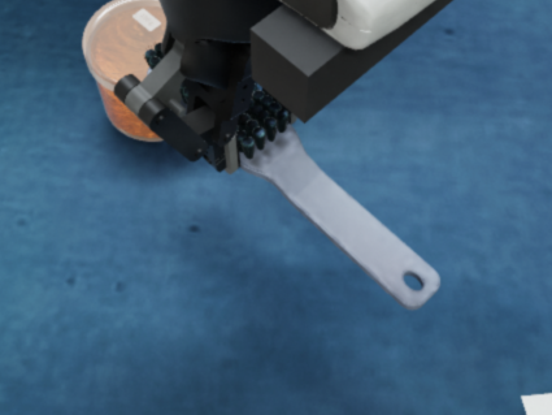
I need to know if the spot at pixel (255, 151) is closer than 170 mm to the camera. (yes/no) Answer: No
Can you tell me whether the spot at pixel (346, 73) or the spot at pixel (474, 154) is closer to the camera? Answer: spot at pixel (346, 73)
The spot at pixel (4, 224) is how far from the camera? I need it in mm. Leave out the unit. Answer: 494
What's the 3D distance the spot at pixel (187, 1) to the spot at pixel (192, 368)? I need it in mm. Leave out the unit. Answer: 269
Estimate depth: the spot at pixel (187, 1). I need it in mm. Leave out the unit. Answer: 254
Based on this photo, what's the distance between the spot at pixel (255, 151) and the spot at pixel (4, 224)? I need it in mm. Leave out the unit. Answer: 217
